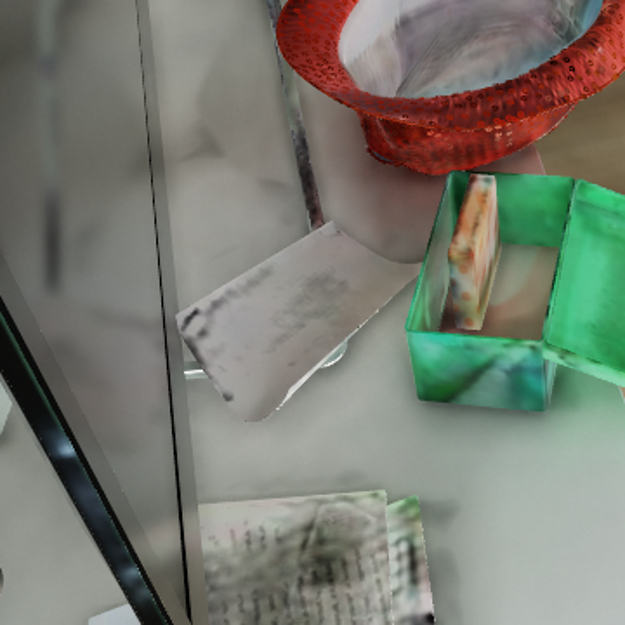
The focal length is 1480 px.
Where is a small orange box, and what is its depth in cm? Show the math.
Pixel: (467, 268)
Edges: (456, 322), (493, 175)
Span in the image = √((493 - 456)² + (322 - 175)²) = 152 px
Actual span ≈ 9.4 cm
Depth = focal length · actual span / span in the image = 1480 · 9.4 / 152 = 91.5 cm
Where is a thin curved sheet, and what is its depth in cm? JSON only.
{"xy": [269, 361], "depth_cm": 89.6}
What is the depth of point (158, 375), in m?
0.786
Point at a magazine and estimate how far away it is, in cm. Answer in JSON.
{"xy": [408, 603], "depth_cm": 79.2}
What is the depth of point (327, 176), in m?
1.037
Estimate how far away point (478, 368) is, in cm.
85.6
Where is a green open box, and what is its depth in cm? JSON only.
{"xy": [601, 297], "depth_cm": 88.1}
